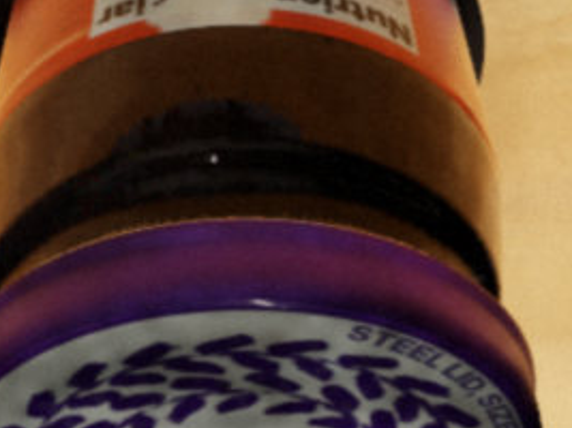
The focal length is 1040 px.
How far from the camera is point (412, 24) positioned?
12.7cm

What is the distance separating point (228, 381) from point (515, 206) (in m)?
0.198

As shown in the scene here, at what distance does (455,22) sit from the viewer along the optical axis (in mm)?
143

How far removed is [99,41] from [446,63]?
0.043 meters

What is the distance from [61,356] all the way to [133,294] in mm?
10

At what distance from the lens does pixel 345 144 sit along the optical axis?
10.9 cm

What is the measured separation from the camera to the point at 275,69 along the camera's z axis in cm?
11.1

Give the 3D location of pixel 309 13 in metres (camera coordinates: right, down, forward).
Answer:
(0.003, -0.023, 0.118)

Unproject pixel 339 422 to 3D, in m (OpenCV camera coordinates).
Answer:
(0.005, 0.022, 0.110)

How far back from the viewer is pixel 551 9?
24.0cm

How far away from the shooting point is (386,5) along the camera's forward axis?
0.126 metres

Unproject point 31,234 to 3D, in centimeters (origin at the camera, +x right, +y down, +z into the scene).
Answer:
(-2.8, 0.2, 11.3)

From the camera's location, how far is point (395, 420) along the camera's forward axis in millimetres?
110

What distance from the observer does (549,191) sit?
0.285 meters

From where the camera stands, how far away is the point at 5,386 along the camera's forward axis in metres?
0.101

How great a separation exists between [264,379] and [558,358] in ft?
0.846
